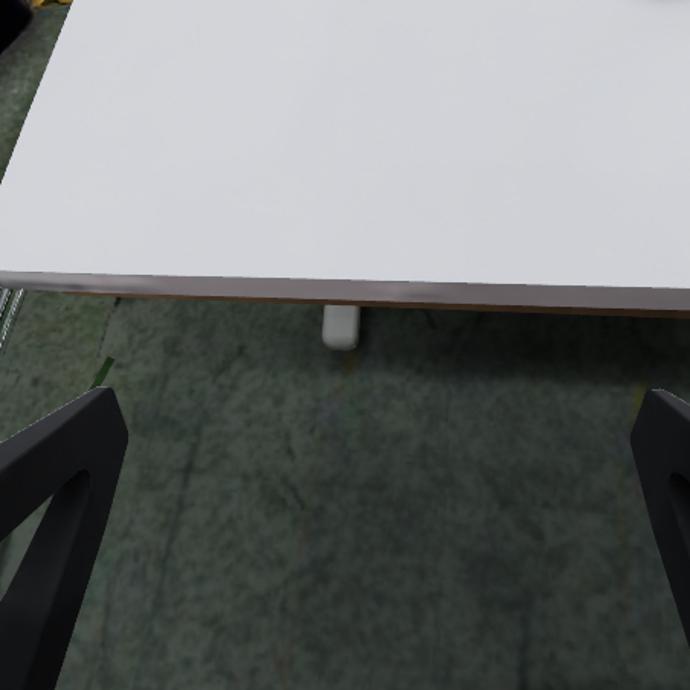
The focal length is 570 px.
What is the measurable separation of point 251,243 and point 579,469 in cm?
77.9

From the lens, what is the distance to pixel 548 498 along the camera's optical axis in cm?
86.1

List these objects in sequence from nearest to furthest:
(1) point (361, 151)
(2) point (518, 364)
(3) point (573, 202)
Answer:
(3) point (573, 202) → (1) point (361, 151) → (2) point (518, 364)

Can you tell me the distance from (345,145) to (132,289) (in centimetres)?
11.4

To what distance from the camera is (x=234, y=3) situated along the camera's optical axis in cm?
28.4

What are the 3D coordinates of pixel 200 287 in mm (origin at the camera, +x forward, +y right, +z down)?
(247, -62, -26)

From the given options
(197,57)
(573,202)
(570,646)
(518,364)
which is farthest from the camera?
(518,364)

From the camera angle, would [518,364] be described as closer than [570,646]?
No

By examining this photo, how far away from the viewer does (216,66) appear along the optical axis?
27.1 cm

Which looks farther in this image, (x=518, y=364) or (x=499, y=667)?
(x=518, y=364)

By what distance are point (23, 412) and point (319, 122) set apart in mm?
1014

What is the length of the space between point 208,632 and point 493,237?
858 mm

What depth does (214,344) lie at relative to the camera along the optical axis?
1.041 meters

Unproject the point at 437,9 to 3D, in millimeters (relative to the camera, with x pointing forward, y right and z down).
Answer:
(259, 45, -163)

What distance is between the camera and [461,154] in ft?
0.757

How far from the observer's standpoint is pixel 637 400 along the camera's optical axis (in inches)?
34.65

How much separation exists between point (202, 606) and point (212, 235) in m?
0.810

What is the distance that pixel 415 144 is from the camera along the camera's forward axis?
0.776ft

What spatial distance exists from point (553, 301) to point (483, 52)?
12.1 cm

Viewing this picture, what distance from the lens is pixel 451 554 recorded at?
86.3 cm

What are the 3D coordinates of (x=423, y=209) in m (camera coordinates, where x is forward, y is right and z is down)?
(0.226, 0.032, -0.056)

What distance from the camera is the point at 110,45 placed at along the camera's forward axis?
11.37 inches
